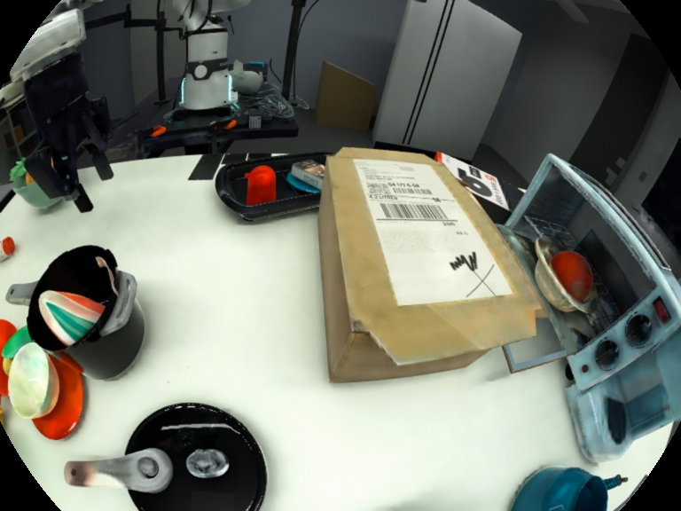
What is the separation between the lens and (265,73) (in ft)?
3.48

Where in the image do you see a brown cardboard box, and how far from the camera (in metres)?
(429, 261), 0.189 metres

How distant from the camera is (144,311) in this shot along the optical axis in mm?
227

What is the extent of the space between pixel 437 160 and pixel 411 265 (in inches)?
16.57

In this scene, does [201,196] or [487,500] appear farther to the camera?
[201,196]

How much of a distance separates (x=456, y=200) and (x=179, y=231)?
0.35m

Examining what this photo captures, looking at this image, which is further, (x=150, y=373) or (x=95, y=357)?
(x=150, y=373)

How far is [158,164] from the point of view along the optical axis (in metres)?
0.42

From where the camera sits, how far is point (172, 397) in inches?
7.08

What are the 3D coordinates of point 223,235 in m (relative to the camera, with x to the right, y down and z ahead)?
(-0.157, -0.027, 0.327)

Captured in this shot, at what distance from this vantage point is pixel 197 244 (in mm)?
308

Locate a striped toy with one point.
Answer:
(76,316)

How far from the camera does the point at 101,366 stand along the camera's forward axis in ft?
0.47

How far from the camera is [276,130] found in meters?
0.60

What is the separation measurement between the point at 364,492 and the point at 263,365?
152mm

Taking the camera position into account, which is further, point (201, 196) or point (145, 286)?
point (201, 196)

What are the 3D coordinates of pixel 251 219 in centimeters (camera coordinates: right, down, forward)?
(-12.7, -5.1, 35.4)

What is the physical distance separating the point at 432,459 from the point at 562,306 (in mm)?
267

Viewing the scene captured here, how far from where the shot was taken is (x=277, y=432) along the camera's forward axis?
184 millimetres
